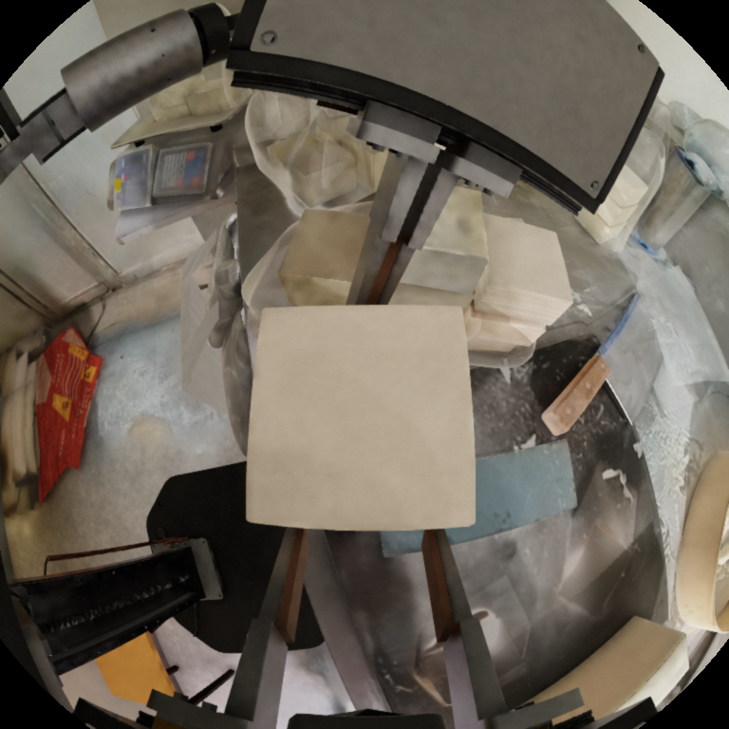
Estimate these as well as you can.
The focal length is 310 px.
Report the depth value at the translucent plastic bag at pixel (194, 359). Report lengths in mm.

The depth of the translucent plastic bag at pixel (194, 359) is 398 mm.

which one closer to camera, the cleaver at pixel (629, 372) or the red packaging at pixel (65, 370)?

When the cleaver at pixel (629, 372) and the red packaging at pixel (65, 370) are compared by distance to the camera, the closer is the cleaver.

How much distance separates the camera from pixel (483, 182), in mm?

From the look of it, pixel (483, 182) is 88 mm from the camera.

